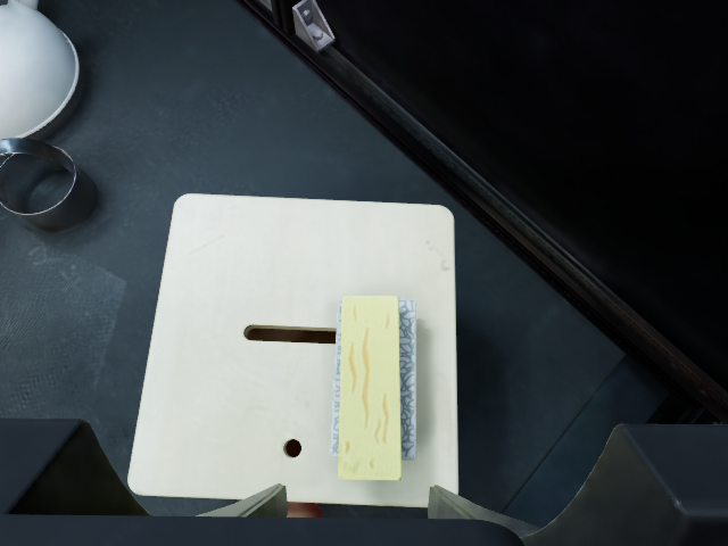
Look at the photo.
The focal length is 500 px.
viewer distance to the dark open cylinder at pixel 73,207: 36 centimetres
foreground pick, the yellow block at pixel 372,445 vs pixel 451,66: the yellow block at pixel 372,445
depth to pixel 514,247: 38 centimetres
